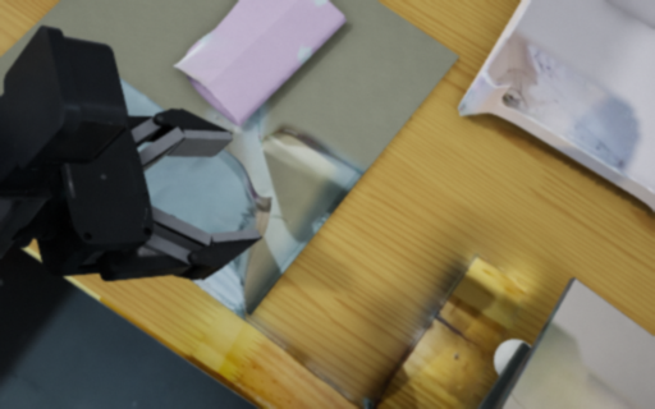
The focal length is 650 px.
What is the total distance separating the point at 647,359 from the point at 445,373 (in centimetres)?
16.6

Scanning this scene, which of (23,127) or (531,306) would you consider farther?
(531,306)

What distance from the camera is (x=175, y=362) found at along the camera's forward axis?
1.319 m

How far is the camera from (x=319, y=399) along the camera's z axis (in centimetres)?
56.2

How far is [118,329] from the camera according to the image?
1324 millimetres

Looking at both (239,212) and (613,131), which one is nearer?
(239,212)

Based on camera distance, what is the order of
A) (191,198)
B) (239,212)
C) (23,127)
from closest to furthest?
(23,127), (239,212), (191,198)

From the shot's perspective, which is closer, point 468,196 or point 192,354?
point 192,354

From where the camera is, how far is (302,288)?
23.20 inches

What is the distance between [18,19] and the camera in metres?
0.633

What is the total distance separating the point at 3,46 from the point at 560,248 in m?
0.572

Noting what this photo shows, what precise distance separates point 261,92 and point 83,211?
30.9 cm

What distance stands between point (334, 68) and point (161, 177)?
0.209 metres

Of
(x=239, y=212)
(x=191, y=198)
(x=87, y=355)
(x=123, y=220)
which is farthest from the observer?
(x=87, y=355)

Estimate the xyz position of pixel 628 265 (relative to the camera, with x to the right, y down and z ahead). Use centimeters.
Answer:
(29.5, 5.9, 63.7)

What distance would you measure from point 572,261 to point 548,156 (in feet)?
0.358

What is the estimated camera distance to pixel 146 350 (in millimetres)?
1318

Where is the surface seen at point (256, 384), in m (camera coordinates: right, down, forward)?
(-0.061, 0.155, 0.559)

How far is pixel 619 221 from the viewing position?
2.131 ft

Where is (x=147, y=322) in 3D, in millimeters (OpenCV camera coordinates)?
(-156, 102, 563)

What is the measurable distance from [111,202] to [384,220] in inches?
12.37

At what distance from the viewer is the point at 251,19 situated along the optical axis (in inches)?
25.17

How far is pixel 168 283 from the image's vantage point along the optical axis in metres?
0.576
